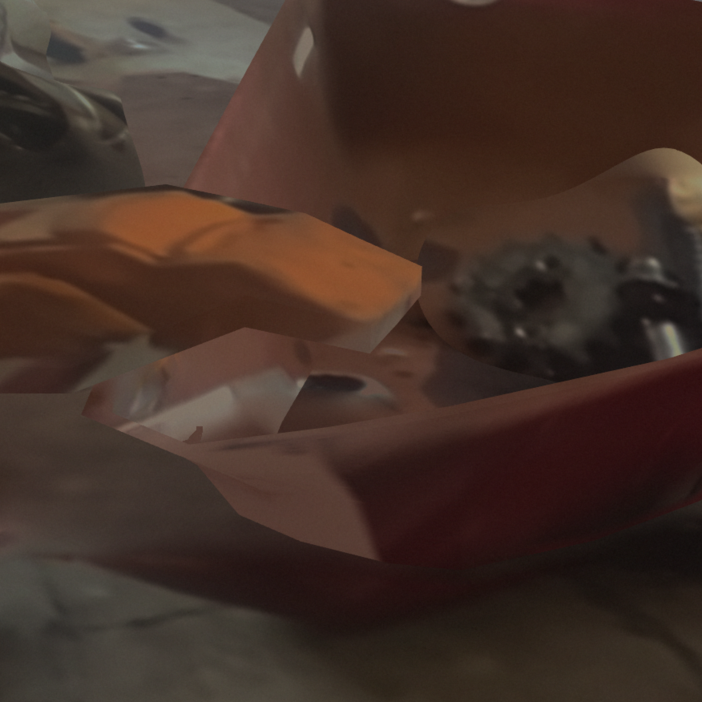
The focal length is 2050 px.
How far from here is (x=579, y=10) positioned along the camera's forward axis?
75.1 cm

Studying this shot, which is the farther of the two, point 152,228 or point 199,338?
point 152,228

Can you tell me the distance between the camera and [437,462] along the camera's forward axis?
0.481 meters

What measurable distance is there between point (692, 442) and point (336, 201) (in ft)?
0.712

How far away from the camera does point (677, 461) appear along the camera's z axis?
0.541 meters

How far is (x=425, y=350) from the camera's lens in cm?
66.4

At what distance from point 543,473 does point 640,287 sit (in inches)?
7.05

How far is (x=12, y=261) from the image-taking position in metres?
0.451

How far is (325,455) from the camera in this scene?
47.7 cm

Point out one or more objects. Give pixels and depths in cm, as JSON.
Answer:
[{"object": "orange angular strip", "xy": [171, 281], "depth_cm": 44.3}]

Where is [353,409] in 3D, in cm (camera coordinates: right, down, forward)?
(0.1, 1.8, 61.7)

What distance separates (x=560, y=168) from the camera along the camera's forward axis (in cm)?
74.0

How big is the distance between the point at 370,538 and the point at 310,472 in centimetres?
4.1

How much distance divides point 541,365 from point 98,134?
7.11 inches

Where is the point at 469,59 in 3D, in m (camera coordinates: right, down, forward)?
(0.044, -0.108, 0.755)

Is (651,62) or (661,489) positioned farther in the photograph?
(651,62)

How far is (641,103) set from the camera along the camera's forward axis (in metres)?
0.742
